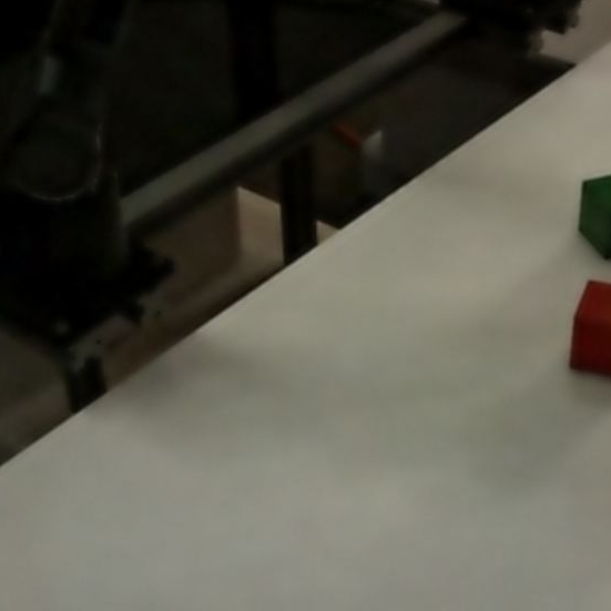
Determine the distance from the red cube located at (602, 335) to the spot at pixel (348, 256).
=> 24.8 cm
Camera-to-spot at pixel (152, 559) range?
=> 83.8 cm or so.
quick q: the spot at pixel (348, 256) farther from cam than the red cube located at (602, 335)?
=> Yes.
Measure how far the spot at pixel (387, 89) and the spot at pixel (277, 540) are from each other.
=> Around 57.7 cm.
Quick one: depth of the spot at pixel (277, 540)?
=> It's 84.6 cm away.
So is the spot at pixel (366, 598) further from the camera than 160 cm, would you say?
=> No.
